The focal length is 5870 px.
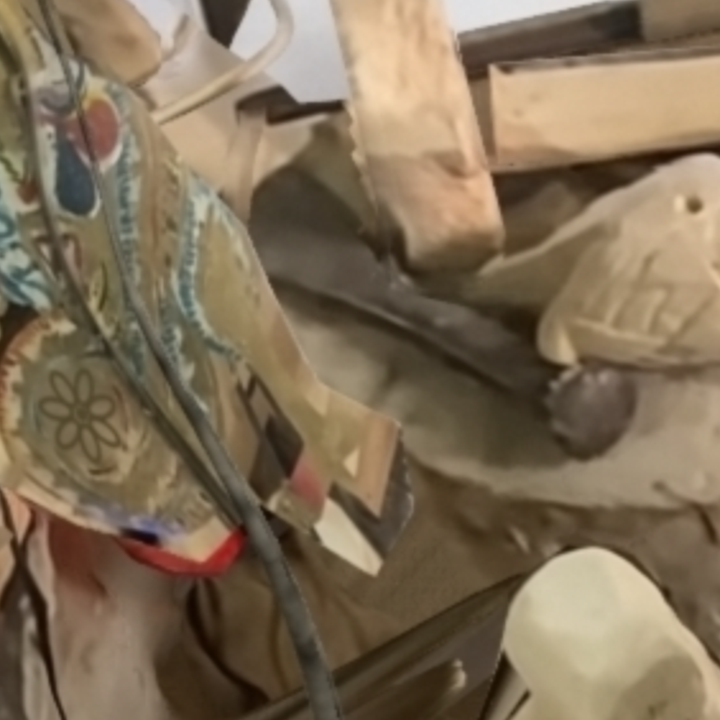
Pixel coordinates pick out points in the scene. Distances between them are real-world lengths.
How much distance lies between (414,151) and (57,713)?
0.955 ft

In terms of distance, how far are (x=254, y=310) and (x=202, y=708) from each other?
0.556 meters

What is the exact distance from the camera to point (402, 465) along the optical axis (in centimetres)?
193.7

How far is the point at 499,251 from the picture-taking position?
2431 millimetres

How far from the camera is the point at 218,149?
252.1 cm

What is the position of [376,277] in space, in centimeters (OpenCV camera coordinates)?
(0.7, -3.5, 244.4)

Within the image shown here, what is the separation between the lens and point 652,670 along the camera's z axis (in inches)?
78.53

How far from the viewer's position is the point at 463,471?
7.815 ft

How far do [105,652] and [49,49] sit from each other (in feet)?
1.955

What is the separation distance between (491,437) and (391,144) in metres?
0.140

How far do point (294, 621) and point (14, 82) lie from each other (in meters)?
0.194

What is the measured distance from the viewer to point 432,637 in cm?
209.9

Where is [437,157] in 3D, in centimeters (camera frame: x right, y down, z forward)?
(3.2, -8.4, 242.9)

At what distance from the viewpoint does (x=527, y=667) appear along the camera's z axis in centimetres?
198.5

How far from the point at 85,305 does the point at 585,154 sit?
0.649m

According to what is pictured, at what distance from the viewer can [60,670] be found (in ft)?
7.663

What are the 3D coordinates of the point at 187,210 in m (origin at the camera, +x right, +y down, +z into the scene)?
(-0.055, -0.048, 1.870)

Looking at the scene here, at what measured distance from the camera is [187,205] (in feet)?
6.135
